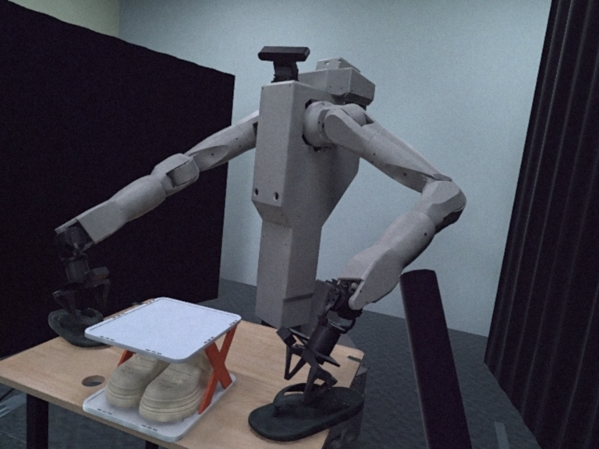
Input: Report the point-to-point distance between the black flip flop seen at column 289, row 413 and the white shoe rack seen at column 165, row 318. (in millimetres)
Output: 350
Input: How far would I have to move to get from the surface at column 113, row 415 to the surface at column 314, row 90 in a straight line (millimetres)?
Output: 1104
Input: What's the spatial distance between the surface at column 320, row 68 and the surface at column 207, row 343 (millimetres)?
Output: 1135
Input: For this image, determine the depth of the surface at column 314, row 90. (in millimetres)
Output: 1383
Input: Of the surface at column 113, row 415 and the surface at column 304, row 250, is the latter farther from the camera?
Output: Yes
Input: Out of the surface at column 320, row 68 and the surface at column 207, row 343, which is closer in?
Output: surface at column 207, row 343
